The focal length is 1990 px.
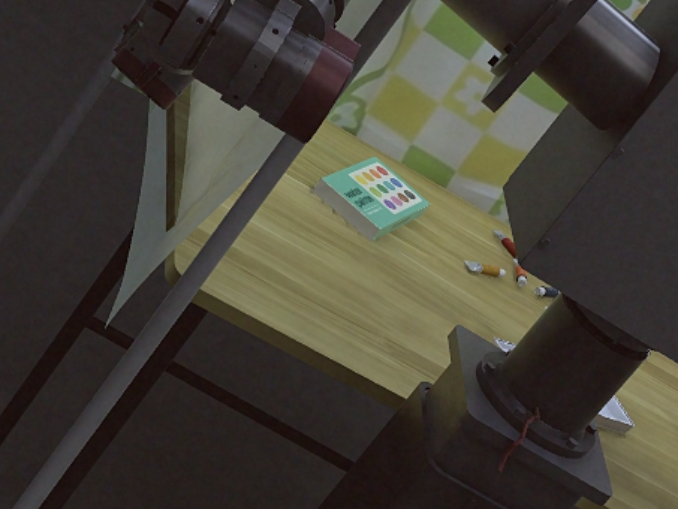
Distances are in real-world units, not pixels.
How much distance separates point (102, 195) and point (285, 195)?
4.987 feet

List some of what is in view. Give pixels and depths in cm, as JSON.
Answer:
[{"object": "teal watercolor paint box", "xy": [370, 186], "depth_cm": 239.9}]

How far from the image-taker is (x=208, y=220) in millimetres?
2104

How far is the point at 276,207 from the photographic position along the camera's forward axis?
2238 mm

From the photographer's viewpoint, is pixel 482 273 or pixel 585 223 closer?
pixel 585 223

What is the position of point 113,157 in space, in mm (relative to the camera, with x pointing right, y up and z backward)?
(-444, 190, -3905)

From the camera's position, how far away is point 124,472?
305.6 centimetres

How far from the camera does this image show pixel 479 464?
6.081 feet

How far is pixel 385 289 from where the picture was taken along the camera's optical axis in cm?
224.1

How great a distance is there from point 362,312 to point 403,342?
5.5 cm

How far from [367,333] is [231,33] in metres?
0.70

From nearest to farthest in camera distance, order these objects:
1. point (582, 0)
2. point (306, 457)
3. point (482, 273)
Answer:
point (582, 0) → point (482, 273) → point (306, 457)

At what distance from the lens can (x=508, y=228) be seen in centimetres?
264.2

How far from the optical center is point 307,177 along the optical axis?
2.36 m

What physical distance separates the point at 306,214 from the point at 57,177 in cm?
150.8

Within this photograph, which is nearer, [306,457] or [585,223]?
[585,223]

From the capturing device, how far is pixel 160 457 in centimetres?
315.1

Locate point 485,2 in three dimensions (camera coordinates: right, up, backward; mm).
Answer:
(125, 215, -1697)
